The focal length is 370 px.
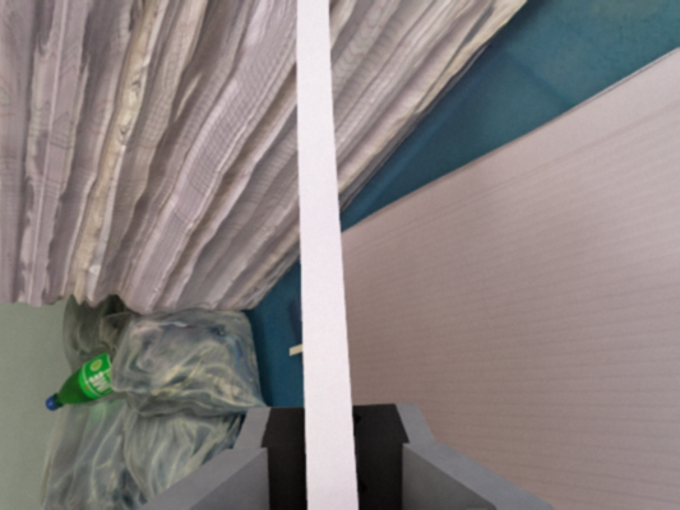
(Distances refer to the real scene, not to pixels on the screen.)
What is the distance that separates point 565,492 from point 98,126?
46.9 cm

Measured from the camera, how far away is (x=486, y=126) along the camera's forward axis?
0.35 m

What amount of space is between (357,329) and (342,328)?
1.130 feet

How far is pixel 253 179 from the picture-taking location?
1.366 feet

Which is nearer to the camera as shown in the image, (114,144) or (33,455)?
(114,144)

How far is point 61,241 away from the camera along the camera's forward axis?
43.9cm

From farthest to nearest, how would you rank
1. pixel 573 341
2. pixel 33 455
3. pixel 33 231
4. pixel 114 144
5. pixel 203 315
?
pixel 33 455 → pixel 203 315 → pixel 33 231 → pixel 114 144 → pixel 573 341

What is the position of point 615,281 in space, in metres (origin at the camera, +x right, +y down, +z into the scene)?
(0.165, 0.016, 0.224)

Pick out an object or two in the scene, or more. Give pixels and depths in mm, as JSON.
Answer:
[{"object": "green plastic bottle", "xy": [92, 378], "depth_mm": 719}]

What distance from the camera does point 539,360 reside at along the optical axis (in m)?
0.25

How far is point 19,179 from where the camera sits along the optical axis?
356 millimetres

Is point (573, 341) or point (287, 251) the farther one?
point (287, 251)

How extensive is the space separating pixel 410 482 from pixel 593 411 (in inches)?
8.35

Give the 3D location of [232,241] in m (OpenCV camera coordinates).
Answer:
(-0.148, -0.019, 0.505)

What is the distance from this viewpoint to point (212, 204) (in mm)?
432

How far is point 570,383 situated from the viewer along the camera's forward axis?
0.23 meters

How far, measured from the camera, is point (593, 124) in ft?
0.82

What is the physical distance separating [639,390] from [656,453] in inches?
1.21
